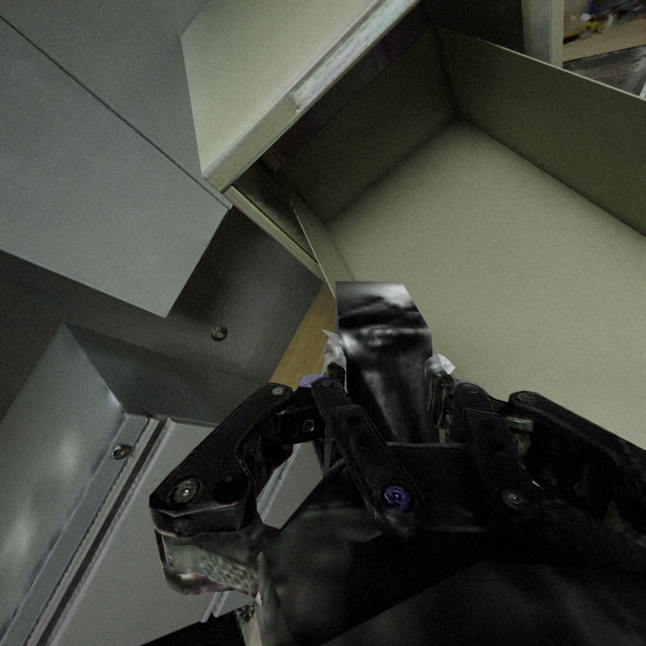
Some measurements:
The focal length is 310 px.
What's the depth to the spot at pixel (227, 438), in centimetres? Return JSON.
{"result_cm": 8.9}
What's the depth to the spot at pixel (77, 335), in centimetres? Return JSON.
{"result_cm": 65.6}
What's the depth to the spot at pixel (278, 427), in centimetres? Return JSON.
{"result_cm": 11.4}
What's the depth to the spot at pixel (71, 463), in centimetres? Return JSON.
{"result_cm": 43.5}
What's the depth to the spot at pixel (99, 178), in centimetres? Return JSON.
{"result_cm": 71.4}
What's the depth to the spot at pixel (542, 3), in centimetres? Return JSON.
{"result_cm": 31.1}
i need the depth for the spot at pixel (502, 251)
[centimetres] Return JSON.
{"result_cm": 43.5}
